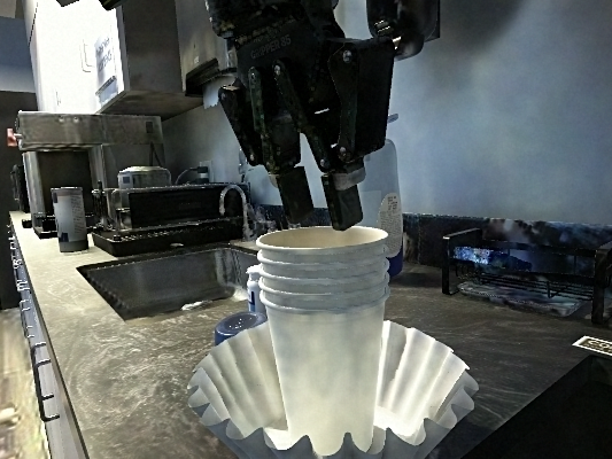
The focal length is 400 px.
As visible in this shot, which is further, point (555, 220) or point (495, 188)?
point (495, 188)

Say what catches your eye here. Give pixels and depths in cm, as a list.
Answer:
- black dish rack (178,218): 110.3 cm
- sponge caddy (597,316): 45.4 cm

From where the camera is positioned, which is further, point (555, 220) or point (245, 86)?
point (555, 220)

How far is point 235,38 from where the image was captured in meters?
0.242

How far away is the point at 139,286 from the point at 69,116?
32.96 inches

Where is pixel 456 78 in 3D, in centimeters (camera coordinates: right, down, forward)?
(26.1, -26.2, 70.0)

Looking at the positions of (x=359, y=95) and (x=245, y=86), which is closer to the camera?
(x=359, y=95)

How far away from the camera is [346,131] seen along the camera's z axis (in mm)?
206

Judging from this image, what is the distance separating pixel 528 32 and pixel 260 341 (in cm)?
59.6

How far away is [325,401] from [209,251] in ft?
3.078

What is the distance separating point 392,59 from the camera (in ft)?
0.649

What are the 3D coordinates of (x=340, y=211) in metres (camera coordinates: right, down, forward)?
(0.021, -0.011, 0.242)

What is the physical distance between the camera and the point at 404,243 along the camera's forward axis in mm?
811

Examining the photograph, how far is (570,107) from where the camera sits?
569 mm

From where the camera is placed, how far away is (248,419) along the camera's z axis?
29.6 centimetres

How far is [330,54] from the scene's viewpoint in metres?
0.204

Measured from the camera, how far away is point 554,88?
58.2cm

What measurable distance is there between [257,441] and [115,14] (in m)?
1.309
